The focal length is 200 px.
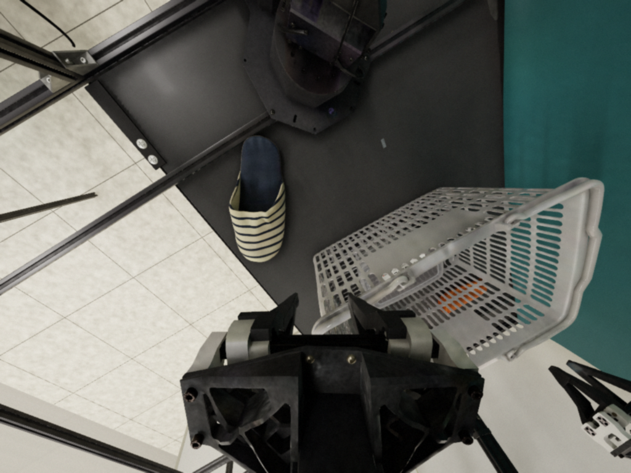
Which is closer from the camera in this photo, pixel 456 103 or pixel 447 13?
pixel 447 13

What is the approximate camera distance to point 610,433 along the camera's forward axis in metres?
0.303

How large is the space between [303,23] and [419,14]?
0.921 feet

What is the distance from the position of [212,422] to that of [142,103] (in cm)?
45.5

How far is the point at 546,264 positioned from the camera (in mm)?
590

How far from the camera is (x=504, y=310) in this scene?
46.5cm

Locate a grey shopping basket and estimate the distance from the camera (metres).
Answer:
[567,293], 0.381 metres

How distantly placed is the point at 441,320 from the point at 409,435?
779 mm

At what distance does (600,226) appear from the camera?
1.452 ft

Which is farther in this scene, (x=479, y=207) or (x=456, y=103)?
(x=456, y=103)

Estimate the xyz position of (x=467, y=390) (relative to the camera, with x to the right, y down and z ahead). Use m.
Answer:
(0.075, 0.076, 0.101)

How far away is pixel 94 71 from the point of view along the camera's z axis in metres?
0.300

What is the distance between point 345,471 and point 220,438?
0.066m

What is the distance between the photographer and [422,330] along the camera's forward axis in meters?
0.122

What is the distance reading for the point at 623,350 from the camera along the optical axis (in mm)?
532

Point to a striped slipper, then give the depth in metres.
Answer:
(264, 241), 0.428 metres

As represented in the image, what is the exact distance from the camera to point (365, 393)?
9.4 centimetres

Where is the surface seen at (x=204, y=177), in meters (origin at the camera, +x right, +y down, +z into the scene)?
(-0.215, -0.116, 0.397)

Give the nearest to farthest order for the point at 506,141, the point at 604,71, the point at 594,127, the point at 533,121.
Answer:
the point at 604,71 → the point at 594,127 → the point at 533,121 → the point at 506,141
